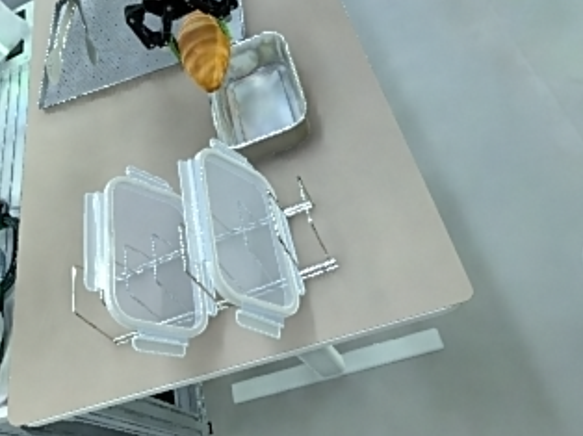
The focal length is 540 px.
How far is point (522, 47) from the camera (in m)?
1.649
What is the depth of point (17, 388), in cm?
71.8
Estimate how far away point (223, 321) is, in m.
0.654
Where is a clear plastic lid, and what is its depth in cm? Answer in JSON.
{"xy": [216, 234], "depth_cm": 54.8}
